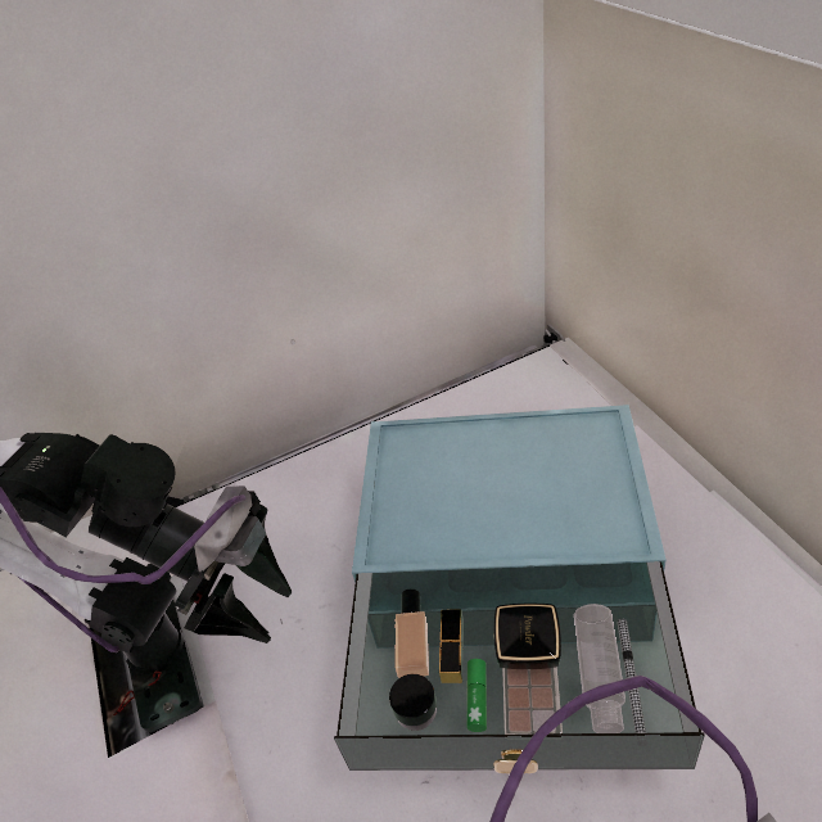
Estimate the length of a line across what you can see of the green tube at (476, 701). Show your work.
True size ≈ 4.5 cm
Edges: (476, 683), (476, 731)
Size in pixels = 731 − 683 = 48 px
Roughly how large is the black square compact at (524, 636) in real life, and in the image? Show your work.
True size ≈ 6.7 cm
Edges: (494, 636), (561, 636)
Size in pixels = 561 − 494 = 67 px
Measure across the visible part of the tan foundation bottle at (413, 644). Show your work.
True size ≈ 3.4 cm
Edges: (395, 644), (427, 644)
Size in pixels = 427 − 395 = 32 px
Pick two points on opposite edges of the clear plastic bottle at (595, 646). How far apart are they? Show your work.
True size ≈ 3.8 cm
Edges: (578, 649), (616, 643)
Size in pixels = √((616 − 578)² + (649 − 643)²) = 38 px
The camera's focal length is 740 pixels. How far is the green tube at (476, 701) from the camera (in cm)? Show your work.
Depth = focal length × true size ÷ size in pixels = 740 × 4.5 ÷ 48 = 69.4 cm
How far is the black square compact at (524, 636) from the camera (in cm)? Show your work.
Depth = focal length × true size ÷ size in pixels = 740 × 6.7 ÷ 67 = 74.0 cm
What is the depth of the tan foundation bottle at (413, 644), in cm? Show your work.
Depth = focal length × true size ÷ size in pixels = 740 × 3.4 ÷ 32 = 78.6 cm
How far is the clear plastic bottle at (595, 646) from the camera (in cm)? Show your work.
Depth = focal length × true size ÷ size in pixels = 740 × 3.8 ÷ 38 = 74.0 cm
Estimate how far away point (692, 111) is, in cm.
81.4
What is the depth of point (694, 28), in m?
0.757
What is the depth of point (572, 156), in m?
1.059
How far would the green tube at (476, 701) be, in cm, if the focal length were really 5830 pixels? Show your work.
Depth = focal length × true size ÷ size in pixels = 5830 × 4.5 ÷ 48 = 546.6 cm
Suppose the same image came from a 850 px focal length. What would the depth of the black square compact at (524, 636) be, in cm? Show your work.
Depth = focal length × true size ÷ size in pixels = 850 × 6.7 ÷ 67 = 85.0 cm
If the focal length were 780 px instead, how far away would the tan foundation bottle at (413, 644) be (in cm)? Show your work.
Depth = focal length × true size ÷ size in pixels = 780 × 3.4 ÷ 32 = 82.9 cm
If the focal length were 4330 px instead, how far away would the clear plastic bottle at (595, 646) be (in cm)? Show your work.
Depth = focal length × true size ÷ size in pixels = 4330 × 3.8 ÷ 38 = 433.0 cm
